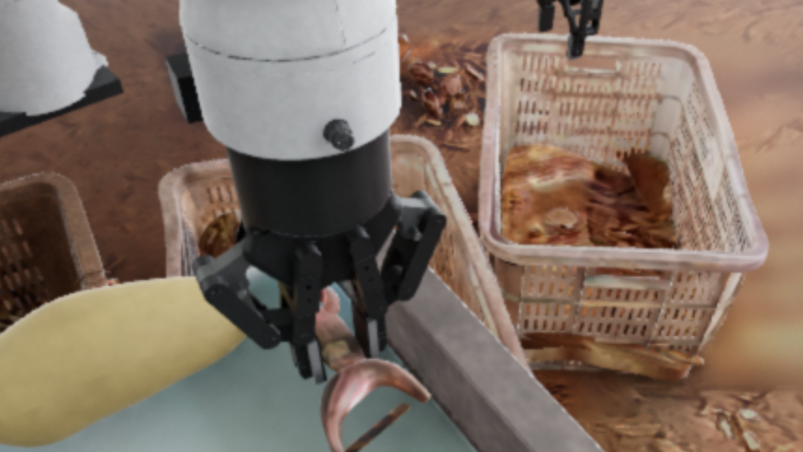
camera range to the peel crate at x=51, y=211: 1081mm
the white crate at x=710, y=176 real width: 365mm
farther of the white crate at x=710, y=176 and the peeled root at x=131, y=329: the white crate
